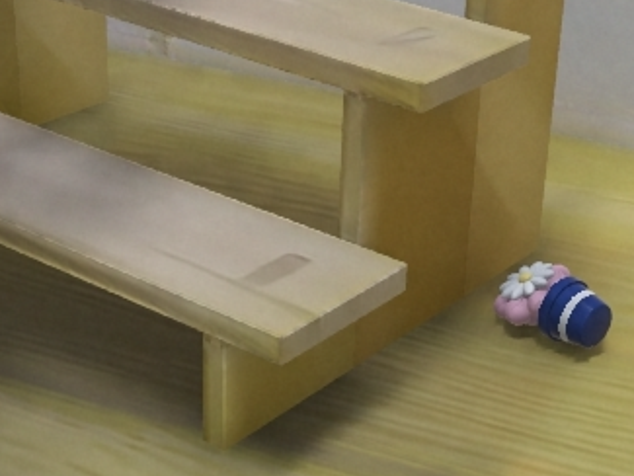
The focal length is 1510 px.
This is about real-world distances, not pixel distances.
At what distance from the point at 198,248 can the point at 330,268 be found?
1.66 inches

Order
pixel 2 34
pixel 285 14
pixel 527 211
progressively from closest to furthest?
pixel 285 14 < pixel 527 211 < pixel 2 34

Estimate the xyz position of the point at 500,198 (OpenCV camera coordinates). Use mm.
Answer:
(67, -15, 552)

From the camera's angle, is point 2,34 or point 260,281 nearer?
point 260,281

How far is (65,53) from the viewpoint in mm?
687

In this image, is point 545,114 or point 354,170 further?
point 545,114

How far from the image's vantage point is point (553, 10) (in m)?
0.541

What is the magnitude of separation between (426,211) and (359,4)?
0.073m

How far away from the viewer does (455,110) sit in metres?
0.507

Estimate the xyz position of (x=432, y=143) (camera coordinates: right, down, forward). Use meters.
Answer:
(0.038, -0.031, 0.502)

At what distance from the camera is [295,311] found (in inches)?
17.22

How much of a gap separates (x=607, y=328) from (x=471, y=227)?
62 millimetres

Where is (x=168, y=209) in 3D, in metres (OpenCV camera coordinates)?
(-0.048, -0.009, 0.496)

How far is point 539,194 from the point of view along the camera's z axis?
576 millimetres

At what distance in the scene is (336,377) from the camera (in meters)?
0.498

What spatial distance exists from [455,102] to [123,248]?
0.121 m

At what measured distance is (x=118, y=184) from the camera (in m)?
0.513

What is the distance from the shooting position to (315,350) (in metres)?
0.482

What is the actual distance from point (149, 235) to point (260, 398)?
0.206 feet

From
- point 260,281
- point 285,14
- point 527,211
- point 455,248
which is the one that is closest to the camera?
point 260,281

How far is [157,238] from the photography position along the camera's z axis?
18.77 inches

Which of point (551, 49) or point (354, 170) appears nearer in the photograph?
point (354, 170)

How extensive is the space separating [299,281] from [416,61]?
0.076m
